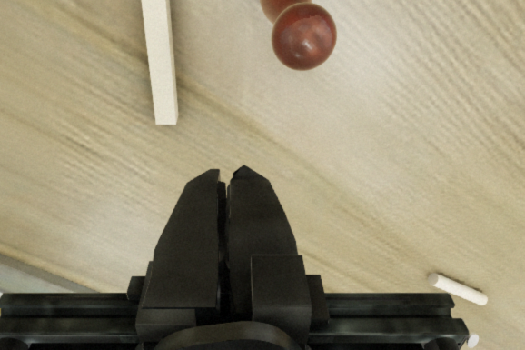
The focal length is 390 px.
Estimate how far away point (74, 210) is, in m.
0.232
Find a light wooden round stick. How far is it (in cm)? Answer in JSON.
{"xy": [435, 279], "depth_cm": 26.3}
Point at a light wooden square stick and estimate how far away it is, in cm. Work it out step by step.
Location: (163, 98)
Endpoints: (148, 56), (173, 54)
Apparent span = sqrt((173 - 148)^2 + (56 - 54)^2) = 25 px
Real span ≈ 1.1 cm
Distance = focal length * real span / apparent span = 390 * 1.1 / 25 = 17.2 cm
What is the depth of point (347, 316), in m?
0.086
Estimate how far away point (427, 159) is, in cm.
21.1
